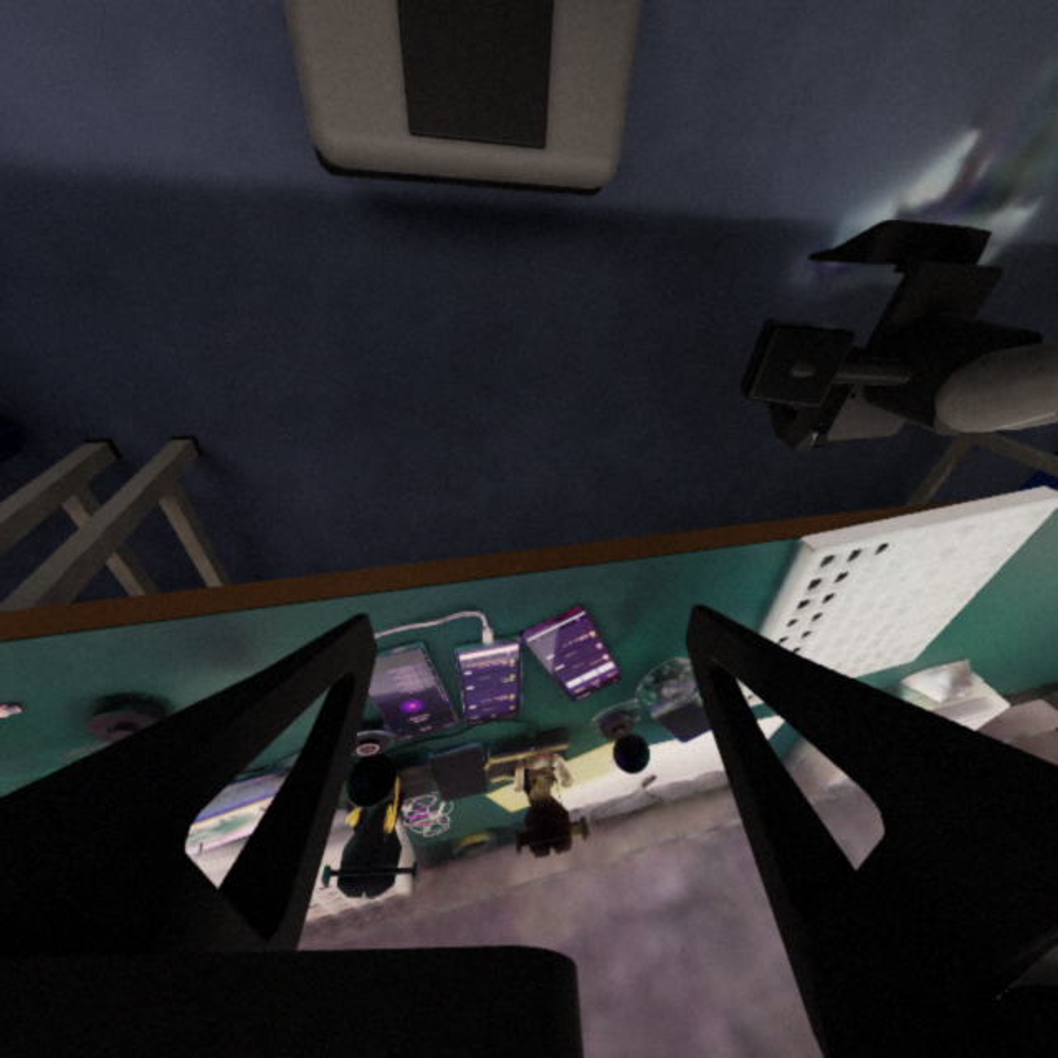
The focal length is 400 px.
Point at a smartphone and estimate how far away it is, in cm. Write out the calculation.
Pixel: (485, 691)
Edges: (460, 686), (520, 677)
Size in the image = √((520 - 460)² + (686 - 677)²) = 61 px
Physical size ≈ 6.8 cm
Depth = focal length × physical size / size in the image = 400 × 6.8 / 61 = 44.6 cm
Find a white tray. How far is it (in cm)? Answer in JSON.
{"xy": [928, 572], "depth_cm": 53.6}
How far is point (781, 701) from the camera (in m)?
0.07
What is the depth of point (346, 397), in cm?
95.3
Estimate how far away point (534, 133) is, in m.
0.60
